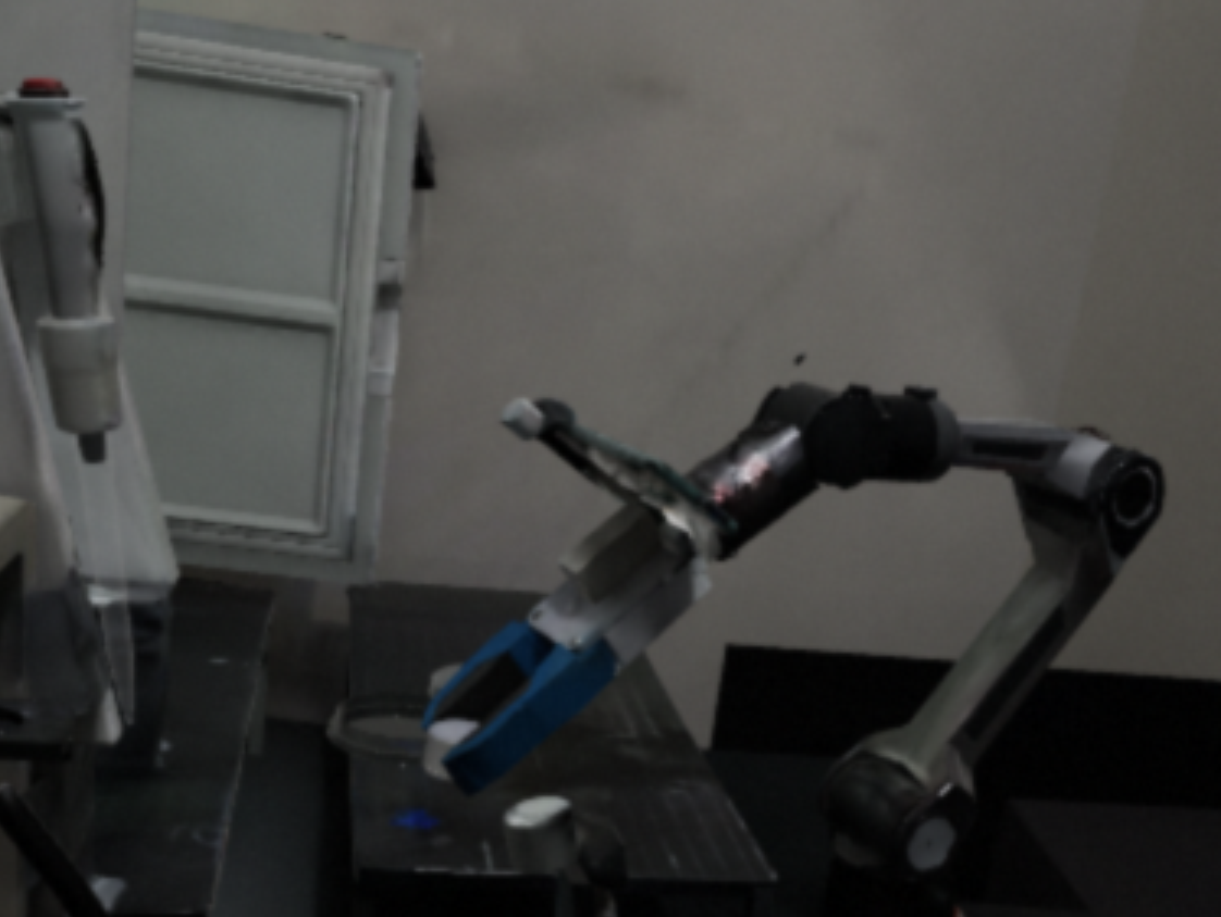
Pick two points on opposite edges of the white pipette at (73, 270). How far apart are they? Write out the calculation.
True size ~ 16.4 cm
Edges: (18, 88), (120, 422)
Size in the image = sqrt((120 - 18)**2 + (422 - 88)**2) = 349 px
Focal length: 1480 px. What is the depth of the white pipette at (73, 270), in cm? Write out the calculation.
Distance from the camera = focal length * true size / size in the image = 1480 * 16.4 / 349 = 69.5 cm
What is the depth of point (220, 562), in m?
1.241
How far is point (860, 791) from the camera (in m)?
1.081
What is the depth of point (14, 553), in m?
0.601
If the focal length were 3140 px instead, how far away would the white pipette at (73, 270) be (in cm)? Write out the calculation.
Distance from the camera = focal length * true size / size in the image = 3140 * 16.4 / 349 = 147.6 cm
